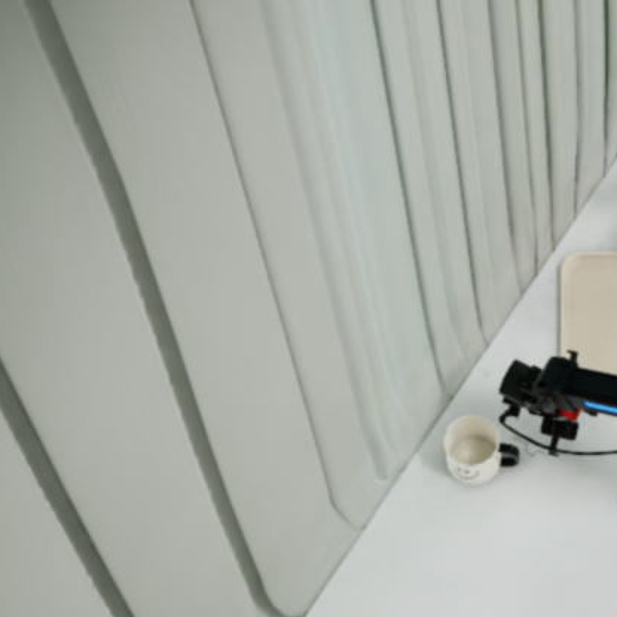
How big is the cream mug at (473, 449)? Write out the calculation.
Real size ≈ 11.4 cm
Endpoints: (449, 425), (496, 472)
Size in pixels = sqrt((496 - 449)^2 + (472 - 425)^2) = 66 px
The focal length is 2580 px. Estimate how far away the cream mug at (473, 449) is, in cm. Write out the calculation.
Depth = focal length * real size / size in pixels = 2580 * 11.4 / 66 = 445.6 cm
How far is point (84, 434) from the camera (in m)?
3.120
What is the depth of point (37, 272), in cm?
279.6
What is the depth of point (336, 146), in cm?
339.0
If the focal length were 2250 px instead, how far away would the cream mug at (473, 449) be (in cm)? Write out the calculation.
Depth = focal length * real size / size in pixels = 2250 * 11.4 / 66 = 388.6 cm
